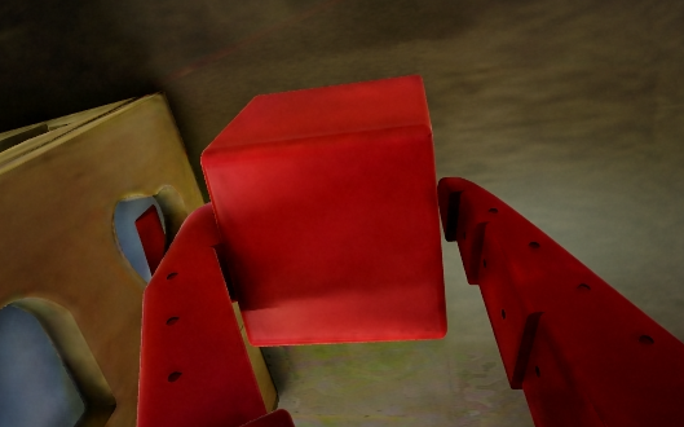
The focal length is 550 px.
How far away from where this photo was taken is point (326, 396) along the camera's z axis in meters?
0.234

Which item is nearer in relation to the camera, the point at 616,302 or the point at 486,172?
the point at 616,302

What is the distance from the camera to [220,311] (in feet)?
0.252

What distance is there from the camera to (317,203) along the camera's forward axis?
85 millimetres

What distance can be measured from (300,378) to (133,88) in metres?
0.132

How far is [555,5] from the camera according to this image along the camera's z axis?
163 mm

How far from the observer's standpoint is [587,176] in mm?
183

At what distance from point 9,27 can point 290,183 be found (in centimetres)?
15.6

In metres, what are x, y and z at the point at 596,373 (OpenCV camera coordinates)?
(0.028, 0.018, 0.063)

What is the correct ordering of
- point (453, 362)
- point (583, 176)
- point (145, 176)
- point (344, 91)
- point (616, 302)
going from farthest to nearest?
1. point (453, 362)
2. point (583, 176)
3. point (145, 176)
4. point (344, 91)
5. point (616, 302)

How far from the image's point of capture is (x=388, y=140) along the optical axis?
0.080 metres

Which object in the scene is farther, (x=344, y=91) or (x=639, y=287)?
(x=639, y=287)

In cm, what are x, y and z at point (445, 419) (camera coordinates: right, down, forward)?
(4.3, 8.6, 23.1)

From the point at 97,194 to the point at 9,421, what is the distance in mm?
55

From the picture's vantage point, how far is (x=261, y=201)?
0.281ft

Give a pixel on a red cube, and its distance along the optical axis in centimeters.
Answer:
(327, 219), 8.6 centimeters

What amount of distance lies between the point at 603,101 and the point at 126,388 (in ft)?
0.525

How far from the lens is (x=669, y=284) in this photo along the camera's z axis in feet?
0.641
